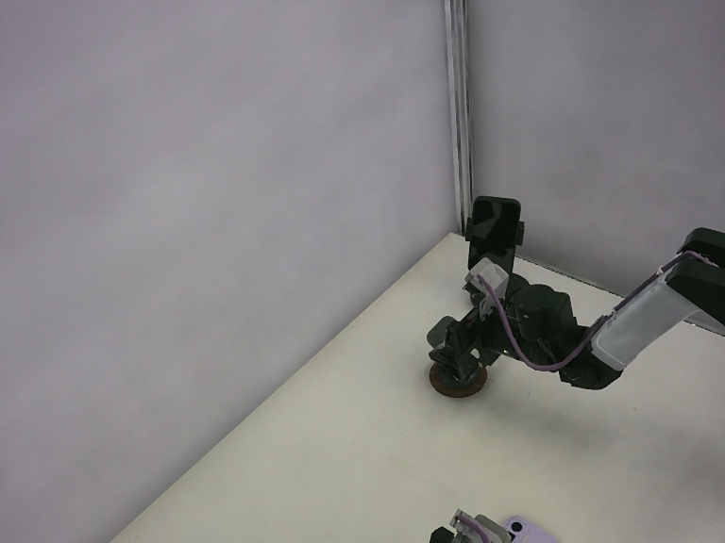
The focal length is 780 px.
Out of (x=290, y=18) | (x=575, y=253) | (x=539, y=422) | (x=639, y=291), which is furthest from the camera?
(x=575, y=253)

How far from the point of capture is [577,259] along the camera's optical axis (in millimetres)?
1470

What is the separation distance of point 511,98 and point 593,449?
1.996ft

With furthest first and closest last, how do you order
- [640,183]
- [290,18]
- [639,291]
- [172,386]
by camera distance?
[640,183], [172,386], [290,18], [639,291]

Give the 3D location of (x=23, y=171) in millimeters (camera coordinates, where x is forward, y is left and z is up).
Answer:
(831, 363, 107)

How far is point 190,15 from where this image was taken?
3.034 ft

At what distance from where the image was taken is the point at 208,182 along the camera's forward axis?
103.7 centimetres

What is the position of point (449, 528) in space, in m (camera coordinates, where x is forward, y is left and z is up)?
(1.075, -0.121, -0.356)

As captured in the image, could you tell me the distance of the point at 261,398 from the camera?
128.6 centimetres

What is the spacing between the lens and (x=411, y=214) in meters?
1.446

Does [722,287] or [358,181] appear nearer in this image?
[722,287]

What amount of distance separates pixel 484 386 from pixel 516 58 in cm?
54.9

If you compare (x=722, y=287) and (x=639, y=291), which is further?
(x=639, y=291)

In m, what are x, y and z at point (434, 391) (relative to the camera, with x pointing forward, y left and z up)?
(1.265, -0.118, -0.196)

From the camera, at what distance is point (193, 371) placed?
3.740ft

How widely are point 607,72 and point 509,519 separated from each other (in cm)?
68.9

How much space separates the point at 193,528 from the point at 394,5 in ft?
2.761

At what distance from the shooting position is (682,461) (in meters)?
1.110

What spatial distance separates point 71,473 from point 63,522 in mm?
75

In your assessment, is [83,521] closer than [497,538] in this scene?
No

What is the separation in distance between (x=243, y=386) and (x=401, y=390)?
257 millimetres

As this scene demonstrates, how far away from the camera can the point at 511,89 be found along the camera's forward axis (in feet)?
4.415

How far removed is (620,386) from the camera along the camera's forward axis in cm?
122.6
